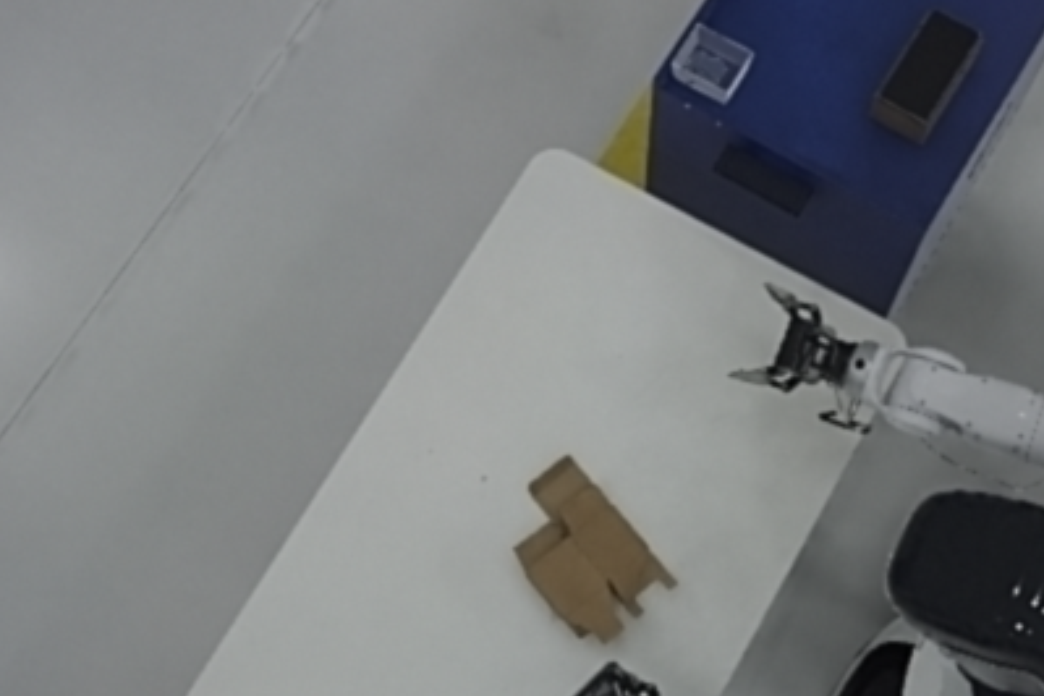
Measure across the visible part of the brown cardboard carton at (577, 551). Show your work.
Actual size ≈ 21.6 cm
Endpoints: (528, 493), (634, 617)
Size in pixels = √((634 − 528)² + (617 − 493)²) = 163 px
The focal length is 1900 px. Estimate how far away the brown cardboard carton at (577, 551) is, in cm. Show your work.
Distance = focal length × actual size / size in pixels = 1900 × 21.6 / 163 = 251.8 cm
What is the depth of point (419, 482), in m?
2.557
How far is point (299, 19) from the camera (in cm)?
361.0
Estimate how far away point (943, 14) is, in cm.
254.6
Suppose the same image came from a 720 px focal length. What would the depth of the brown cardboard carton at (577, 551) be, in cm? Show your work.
Distance = focal length × actual size / size in pixels = 720 × 21.6 / 163 = 95.4 cm
